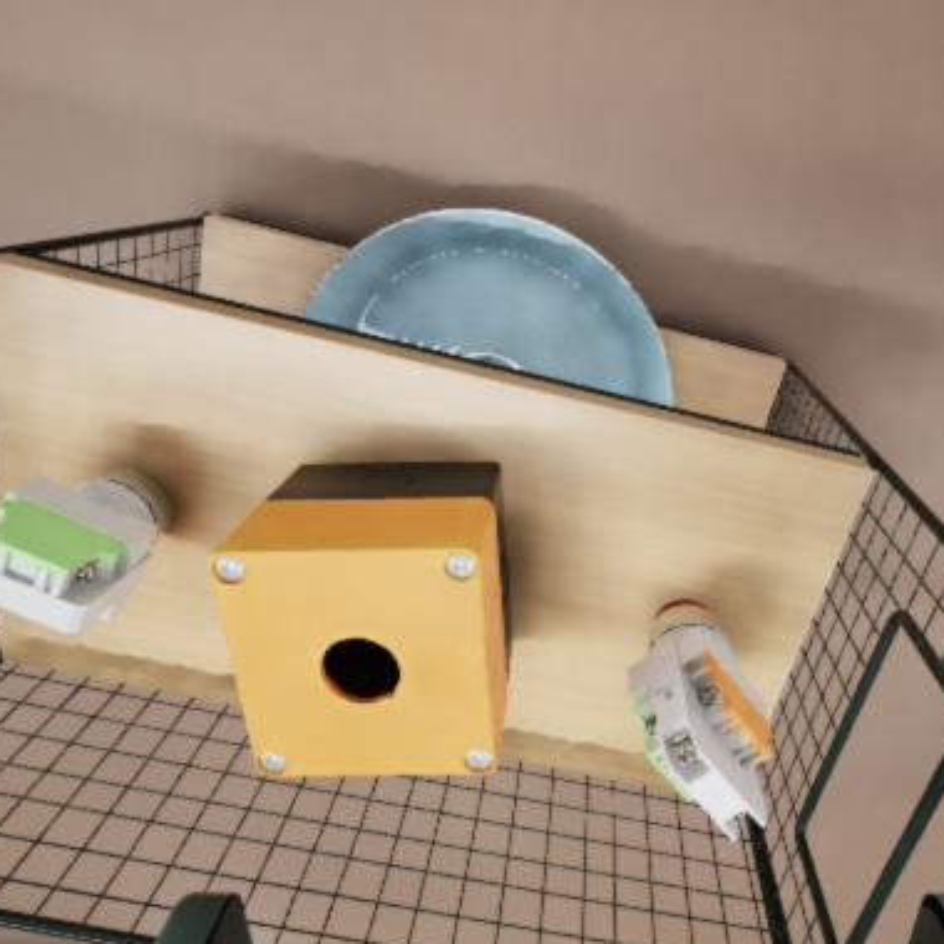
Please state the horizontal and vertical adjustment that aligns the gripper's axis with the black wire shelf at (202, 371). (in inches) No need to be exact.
The alignment correction needed for the black wire shelf at (202, 371) in the tool frame is 5 in left and 1 in up.

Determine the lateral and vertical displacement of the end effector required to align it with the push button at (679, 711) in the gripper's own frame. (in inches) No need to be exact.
In the tool frame, pointing the fingers straight at the push button at (679, 711) calls for a shift of 1 in right and 2 in down.

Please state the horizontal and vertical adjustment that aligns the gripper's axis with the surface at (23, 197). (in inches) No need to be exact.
The alignment correction needed for the surface at (23, 197) in the tool frame is 11 in left and 3 in up.

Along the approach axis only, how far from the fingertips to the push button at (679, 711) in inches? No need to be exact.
The forward offset of the push button at (679, 711) from the gripper's fingertips along the gripper's pointing direction is 3 in.

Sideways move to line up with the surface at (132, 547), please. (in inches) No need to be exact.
The lateral move that lines the hand up with the surface at (132, 547) is 5 in left.

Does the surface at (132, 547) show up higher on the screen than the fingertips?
Yes.

